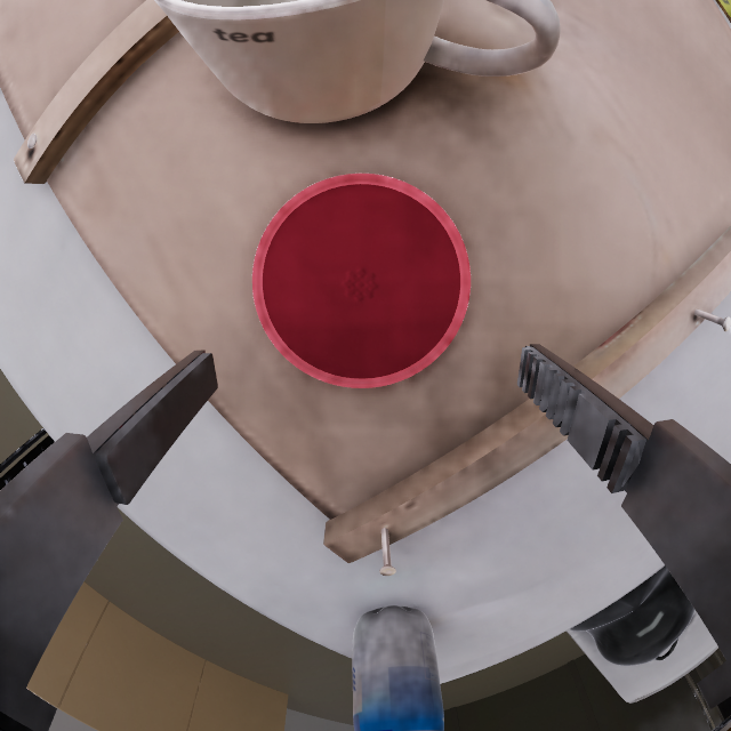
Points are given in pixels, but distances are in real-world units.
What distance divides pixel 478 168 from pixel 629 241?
3.47 inches

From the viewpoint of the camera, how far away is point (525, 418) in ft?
0.515

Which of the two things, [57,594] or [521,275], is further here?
[521,275]

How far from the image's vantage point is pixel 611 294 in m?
0.147

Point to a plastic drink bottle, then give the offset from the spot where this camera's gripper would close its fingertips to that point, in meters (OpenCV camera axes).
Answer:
[396,659], offset (0.020, 0.200, 0.083)

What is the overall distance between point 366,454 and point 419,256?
0.323 ft

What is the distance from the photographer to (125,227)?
133mm

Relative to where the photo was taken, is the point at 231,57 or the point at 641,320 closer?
the point at 231,57

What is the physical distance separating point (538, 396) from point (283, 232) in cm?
11.1

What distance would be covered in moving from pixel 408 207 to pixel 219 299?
0.293 ft

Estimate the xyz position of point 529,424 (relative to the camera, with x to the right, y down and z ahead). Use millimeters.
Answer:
(76, 27, 152)

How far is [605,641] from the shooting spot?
0.547 meters

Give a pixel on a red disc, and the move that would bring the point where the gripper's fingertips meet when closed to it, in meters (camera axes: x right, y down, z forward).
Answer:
(383, 271), offset (0.006, -0.039, 0.040)

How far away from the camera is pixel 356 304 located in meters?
0.146

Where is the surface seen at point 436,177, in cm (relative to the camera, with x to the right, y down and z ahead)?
(2.9, -7.7, 13.0)

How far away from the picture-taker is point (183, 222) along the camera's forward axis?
0.439 feet

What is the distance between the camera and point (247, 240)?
13.8 centimetres

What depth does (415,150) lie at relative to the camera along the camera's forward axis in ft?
0.412

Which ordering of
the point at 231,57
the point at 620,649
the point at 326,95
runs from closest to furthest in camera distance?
the point at 231,57, the point at 326,95, the point at 620,649
